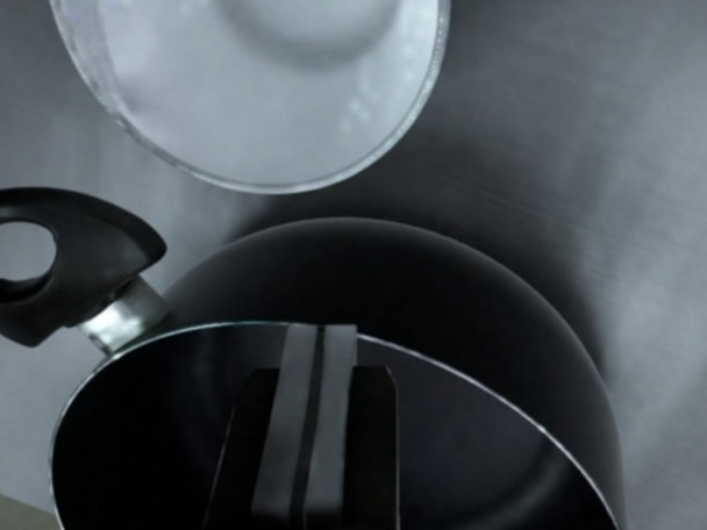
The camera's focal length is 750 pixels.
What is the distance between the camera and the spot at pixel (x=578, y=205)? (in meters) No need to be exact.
0.32 m
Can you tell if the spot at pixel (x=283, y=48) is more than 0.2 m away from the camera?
Yep
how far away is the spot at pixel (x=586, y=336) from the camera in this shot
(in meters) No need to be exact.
0.35 m
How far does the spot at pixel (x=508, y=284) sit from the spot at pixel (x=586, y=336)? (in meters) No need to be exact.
0.07 m
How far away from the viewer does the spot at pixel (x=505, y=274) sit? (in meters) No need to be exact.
0.31 m
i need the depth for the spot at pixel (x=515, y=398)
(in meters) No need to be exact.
0.25 m
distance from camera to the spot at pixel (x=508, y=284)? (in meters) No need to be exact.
0.30 m
